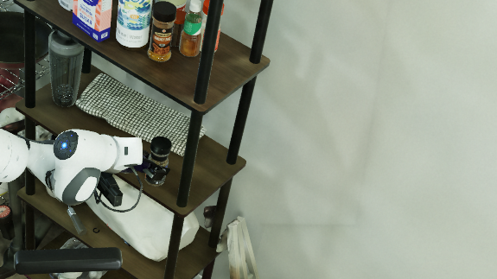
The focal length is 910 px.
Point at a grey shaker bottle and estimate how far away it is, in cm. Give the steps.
Location: (69, 75)
Endpoints: (50, 76), (80, 79)
Size in pixels = √((80 − 50)² + (79 − 76)²) = 30 px
Real size ≈ 7.9 cm
Distance from the camera = focal length × real size / size in pixels = 910 × 7.9 / 30 = 239.6 cm
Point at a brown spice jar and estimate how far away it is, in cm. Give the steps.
Location: (158, 35)
Endpoints: (150, 37), (171, 40)
Size in pixels = √((171 − 150)² + (40 − 37)²) = 21 px
Real size ≈ 4.9 cm
Distance from the camera = focal length × real size / size in pixels = 910 × 4.9 / 21 = 212.3 cm
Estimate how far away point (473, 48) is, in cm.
206.4
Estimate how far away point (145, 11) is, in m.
2.11
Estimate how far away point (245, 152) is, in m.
2.66
